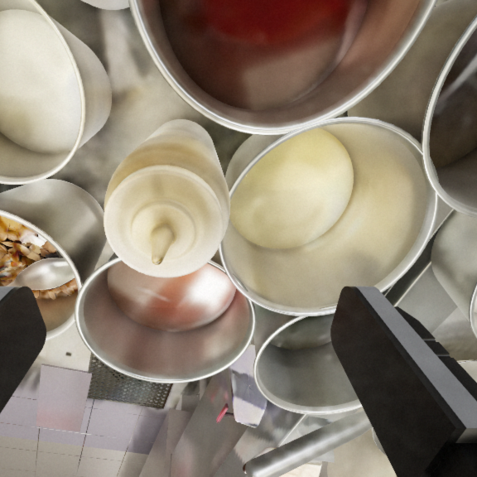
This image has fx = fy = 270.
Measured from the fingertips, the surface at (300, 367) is 0.338 m away.
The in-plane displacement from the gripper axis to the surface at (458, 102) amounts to 0.235 m to the right and 0.049 m up.
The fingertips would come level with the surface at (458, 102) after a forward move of 0.214 m.
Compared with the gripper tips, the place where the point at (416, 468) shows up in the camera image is lower.
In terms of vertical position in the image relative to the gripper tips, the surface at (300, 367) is further down.
